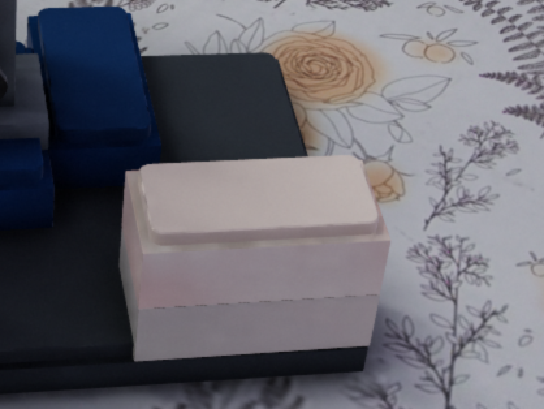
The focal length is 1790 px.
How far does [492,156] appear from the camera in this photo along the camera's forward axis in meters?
0.56

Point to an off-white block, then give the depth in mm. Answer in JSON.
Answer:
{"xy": [228, 336], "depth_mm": 468}

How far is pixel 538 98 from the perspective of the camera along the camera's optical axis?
58.9cm

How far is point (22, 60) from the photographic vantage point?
1.674 feet

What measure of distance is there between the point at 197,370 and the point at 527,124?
0.16 m

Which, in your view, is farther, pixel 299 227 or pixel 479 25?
pixel 479 25

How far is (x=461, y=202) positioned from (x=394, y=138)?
3.4 centimetres

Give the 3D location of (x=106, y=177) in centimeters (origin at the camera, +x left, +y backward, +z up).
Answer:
(4.7, -50.8, 0.8)

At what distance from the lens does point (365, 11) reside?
616mm

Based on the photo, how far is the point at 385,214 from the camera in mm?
538

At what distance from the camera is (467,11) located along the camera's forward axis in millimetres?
622

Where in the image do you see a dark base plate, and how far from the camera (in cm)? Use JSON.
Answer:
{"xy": [27, 324], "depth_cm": 46.6}

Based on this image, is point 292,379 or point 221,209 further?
point 292,379

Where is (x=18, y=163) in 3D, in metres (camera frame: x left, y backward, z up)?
(0.069, -0.485, 0.011)

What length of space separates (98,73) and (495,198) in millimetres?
128

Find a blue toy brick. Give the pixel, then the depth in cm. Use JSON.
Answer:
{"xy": [17, 172], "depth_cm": 48.3}

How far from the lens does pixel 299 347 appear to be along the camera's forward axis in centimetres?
47.6

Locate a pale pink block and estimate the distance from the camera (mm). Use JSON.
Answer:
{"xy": [263, 210], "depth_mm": 452}

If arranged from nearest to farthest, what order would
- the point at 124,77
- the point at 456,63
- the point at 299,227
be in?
the point at 299,227 < the point at 124,77 < the point at 456,63

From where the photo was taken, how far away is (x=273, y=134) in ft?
1.76

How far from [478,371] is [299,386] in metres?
0.05
